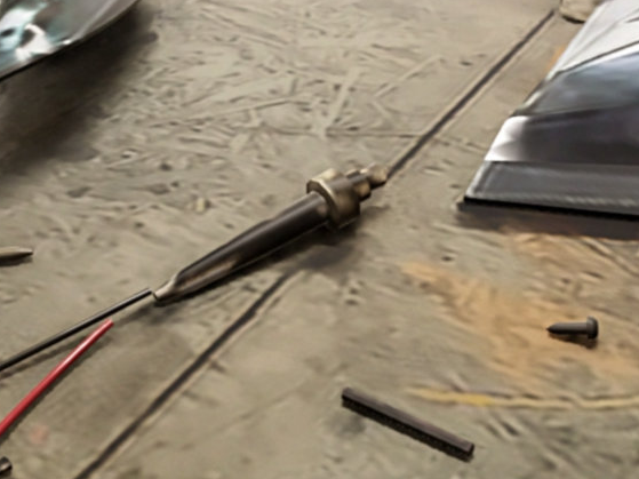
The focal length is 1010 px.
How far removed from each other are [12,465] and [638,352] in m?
0.180

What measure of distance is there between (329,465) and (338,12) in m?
0.316

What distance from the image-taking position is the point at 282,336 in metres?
0.313

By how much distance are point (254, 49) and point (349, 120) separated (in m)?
0.088

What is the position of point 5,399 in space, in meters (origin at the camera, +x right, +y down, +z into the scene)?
(-0.090, 0.046, 0.296)

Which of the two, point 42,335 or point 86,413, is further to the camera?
point 42,335

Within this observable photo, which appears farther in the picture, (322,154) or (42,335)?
(322,154)

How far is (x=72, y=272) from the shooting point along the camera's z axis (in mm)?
347

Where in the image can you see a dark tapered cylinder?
[352,188]

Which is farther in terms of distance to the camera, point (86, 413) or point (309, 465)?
point (86, 413)

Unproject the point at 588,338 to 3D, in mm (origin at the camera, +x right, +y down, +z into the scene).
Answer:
(81, 30, 300)

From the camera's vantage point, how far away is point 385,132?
1.376 ft

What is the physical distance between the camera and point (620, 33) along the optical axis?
0.417 meters

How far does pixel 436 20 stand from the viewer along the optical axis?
51.6 centimetres

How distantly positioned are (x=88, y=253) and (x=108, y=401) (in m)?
0.078

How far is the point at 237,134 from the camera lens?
1.387ft

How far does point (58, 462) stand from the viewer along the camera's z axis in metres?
0.274

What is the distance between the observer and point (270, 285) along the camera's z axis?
1.101 ft
